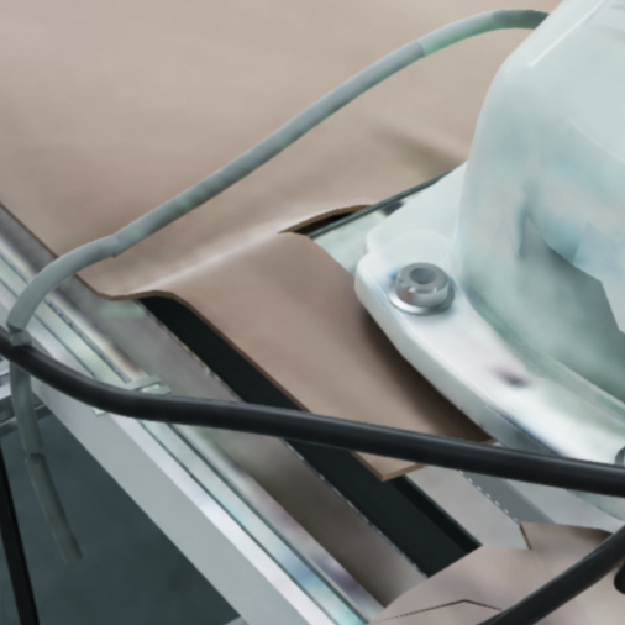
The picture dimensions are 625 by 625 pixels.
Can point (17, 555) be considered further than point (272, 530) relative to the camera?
Yes

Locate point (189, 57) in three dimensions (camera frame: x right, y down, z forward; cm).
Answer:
(-4.3, -8.9, 56.3)

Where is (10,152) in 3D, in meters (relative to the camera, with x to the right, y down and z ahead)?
(-0.096, -0.051, 0.515)

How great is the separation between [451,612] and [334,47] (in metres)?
0.280

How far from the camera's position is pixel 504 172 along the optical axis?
0.382 metres

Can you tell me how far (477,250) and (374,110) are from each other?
155mm

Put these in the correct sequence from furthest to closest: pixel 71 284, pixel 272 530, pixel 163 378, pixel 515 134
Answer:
pixel 71 284 → pixel 163 378 → pixel 272 530 → pixel 515 134

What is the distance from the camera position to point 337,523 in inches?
16.38

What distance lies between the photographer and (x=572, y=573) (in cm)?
32.4

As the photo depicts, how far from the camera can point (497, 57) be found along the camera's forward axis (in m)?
0.571

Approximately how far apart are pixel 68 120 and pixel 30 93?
0.021m

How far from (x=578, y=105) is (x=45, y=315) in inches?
6.98

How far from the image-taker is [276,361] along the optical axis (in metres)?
0.402

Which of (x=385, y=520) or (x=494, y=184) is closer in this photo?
(x=494, y=184)

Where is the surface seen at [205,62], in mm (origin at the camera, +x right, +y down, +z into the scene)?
(-37, -87, 561)

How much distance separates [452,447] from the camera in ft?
1.186

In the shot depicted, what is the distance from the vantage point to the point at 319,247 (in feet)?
1.437

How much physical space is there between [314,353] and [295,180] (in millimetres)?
116

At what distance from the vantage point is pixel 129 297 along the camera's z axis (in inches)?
17.56

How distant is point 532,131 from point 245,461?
12.2cm

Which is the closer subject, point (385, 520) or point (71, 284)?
point (385, 520)

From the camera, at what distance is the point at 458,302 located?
1.315 feet

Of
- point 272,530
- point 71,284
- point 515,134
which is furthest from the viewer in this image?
point 71,284
